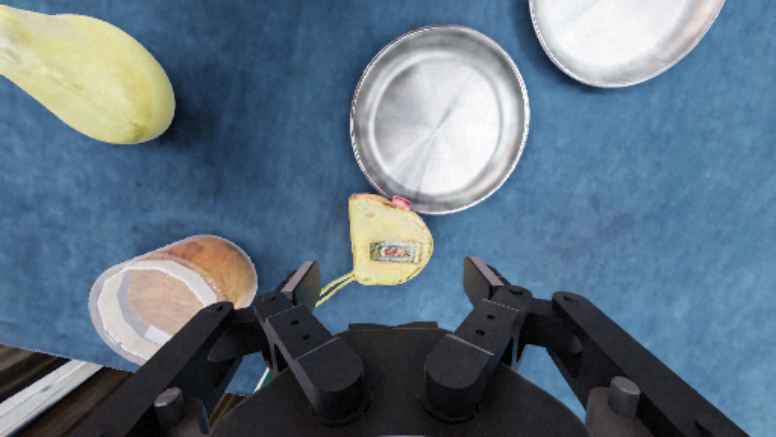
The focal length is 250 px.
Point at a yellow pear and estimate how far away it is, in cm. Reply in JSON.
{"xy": [126, 76], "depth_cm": 15.4}
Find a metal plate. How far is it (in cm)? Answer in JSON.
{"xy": [458, 84], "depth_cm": 19.5}
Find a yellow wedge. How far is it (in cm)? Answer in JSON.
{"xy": [385, 226], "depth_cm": 19.1}
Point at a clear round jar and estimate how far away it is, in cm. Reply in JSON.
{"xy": [226, 260], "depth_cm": 20.4}
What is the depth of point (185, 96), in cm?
20.0
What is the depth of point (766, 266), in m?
0.23
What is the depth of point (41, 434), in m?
0.37
